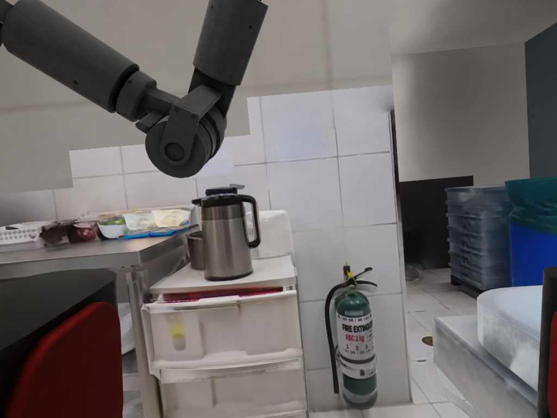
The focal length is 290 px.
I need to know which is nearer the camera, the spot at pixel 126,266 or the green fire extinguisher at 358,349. the spot at pixel 126,266
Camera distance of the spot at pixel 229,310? 0.730 m
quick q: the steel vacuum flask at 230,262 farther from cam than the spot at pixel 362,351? no
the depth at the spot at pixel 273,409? 0.771 m
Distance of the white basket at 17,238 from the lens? 0.902 m
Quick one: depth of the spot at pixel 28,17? 0.320 m
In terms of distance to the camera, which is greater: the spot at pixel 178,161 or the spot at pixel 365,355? the spot at pixel 365,355
